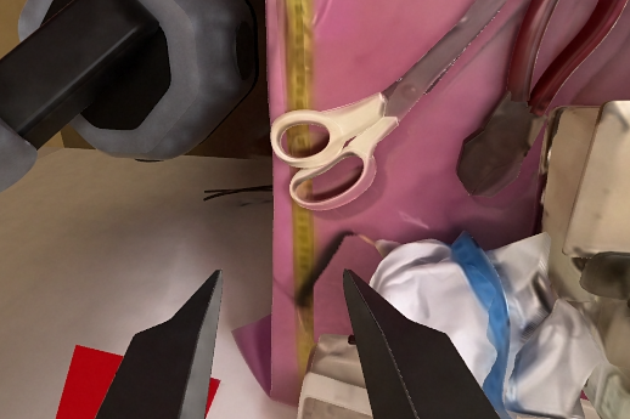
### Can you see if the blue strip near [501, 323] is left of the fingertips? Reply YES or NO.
NO.

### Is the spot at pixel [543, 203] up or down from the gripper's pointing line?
Down.

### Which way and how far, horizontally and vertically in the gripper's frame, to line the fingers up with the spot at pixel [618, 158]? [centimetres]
16.0 cm right / 1.2 cm up.

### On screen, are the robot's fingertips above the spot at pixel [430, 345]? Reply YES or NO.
YES.

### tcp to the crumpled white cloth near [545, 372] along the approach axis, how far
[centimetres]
8.5 cm.

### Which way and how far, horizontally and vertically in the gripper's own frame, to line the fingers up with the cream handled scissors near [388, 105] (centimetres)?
8.3 cm right / 2.3 cm up.

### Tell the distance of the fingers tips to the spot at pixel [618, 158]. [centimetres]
17.8 cm.

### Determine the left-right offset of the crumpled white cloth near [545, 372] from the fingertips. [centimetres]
15.8 cm right.

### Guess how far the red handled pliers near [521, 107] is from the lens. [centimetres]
24.8 cm.

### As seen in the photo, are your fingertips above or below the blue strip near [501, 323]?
Above.

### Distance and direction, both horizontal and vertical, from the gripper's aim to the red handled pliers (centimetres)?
16.2 cm right / 2.5 cm up.

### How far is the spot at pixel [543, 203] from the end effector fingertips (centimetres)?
24.2 cm.

